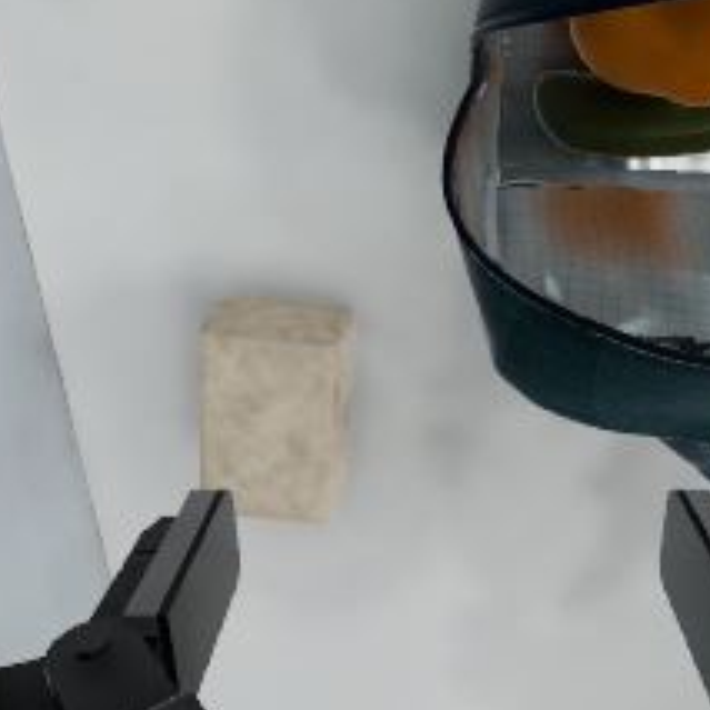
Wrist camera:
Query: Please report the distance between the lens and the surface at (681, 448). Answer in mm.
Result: The camera is 224 mm from the surface at (681, 448).
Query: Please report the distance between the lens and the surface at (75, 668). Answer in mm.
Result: The camera is 106 mm from the surface at (75, 668).
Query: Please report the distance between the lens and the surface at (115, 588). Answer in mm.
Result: The camera is 129 mm from the surface at (115, 588).
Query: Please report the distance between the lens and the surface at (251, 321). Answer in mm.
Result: The camera is 345 mm from the surface at (251, 321).
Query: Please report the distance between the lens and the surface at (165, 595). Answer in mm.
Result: The camera is 120 mm from the surface at (165, 595).
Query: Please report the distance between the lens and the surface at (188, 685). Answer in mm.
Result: The camera is 126 mm from the surface at (188, 685).
